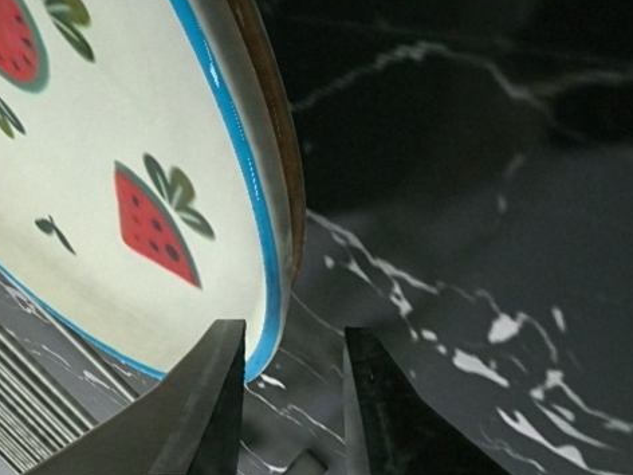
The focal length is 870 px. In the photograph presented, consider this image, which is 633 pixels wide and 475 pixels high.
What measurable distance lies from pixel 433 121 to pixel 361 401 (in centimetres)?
6.1

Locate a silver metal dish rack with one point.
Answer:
(4,393)

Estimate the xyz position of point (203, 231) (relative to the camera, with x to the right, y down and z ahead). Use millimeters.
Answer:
(-24, -1, 184)

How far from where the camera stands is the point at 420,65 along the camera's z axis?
0.142 m

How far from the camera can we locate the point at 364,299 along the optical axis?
20.9 centimetres

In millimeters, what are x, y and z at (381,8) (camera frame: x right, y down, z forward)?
(10, -37, 140)

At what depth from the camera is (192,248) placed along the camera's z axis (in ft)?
0.636

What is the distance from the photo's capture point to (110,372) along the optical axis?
30.2 cm

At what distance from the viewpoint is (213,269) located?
19.1 cm

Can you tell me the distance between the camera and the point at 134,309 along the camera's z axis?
241 mm

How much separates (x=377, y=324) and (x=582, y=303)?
0.067 m

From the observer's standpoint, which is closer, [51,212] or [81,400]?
[51,212]

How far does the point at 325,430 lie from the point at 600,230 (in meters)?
0.166

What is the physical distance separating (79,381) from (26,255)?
0.821ft

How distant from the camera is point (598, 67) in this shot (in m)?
0.119

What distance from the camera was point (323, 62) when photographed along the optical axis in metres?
0.159

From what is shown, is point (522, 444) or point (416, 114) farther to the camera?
point (522, 444)

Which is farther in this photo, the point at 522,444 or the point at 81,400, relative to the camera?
the point at 81,400
